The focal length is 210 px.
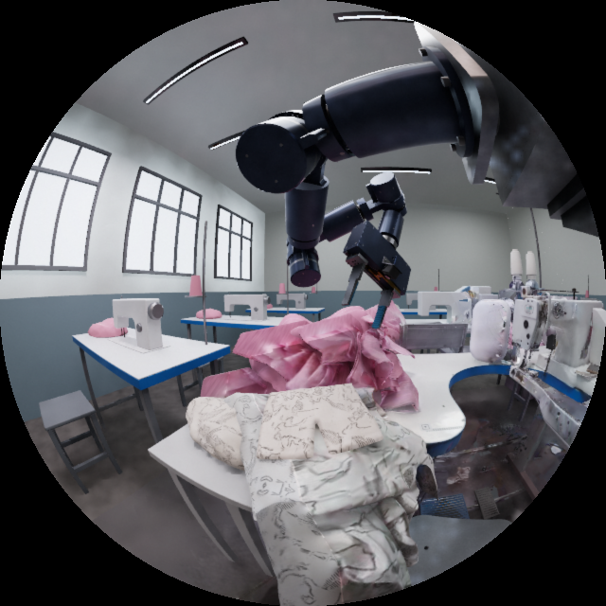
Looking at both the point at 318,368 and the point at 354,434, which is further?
the point at 318,368

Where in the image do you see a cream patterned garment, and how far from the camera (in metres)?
(282, 425), 0.299 metres

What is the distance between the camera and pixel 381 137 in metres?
0.156

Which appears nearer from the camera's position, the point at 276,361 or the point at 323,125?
the point at 323,125

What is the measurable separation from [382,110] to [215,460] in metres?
0.557

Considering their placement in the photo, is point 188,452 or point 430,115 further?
point 188,452

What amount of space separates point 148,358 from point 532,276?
1682mm

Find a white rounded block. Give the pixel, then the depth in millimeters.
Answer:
(484, 323), 564 millimeters

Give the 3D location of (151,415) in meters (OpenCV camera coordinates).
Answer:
(-0.574, 0.424, 0.563)

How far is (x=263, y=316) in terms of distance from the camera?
1.959m

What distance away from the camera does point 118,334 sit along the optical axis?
100.2 cm

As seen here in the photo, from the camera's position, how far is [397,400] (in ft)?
1.311

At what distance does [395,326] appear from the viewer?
0.917 meters

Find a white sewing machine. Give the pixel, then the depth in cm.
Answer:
[525,326], 33.8 cm

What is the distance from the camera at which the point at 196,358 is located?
2.538 feet

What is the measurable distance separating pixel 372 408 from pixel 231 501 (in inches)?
12.73

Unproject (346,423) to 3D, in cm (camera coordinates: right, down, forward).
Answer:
(6.7, 18.8, 28.4)

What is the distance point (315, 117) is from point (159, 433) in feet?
3.322

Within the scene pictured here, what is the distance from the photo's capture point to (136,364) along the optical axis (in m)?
0.611

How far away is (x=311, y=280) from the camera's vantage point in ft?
1.665
